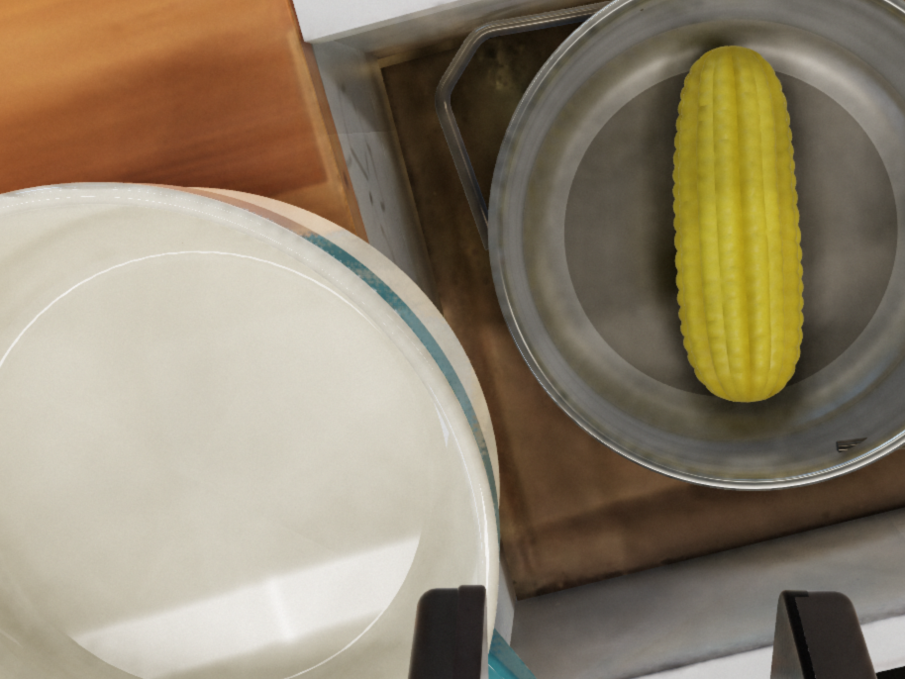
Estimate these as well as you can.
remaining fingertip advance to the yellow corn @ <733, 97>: 0.211m
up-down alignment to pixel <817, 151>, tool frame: down by 0.019m
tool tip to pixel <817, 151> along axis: 0.231m
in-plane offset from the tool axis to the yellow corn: right by 0.039m, up by 0.002m
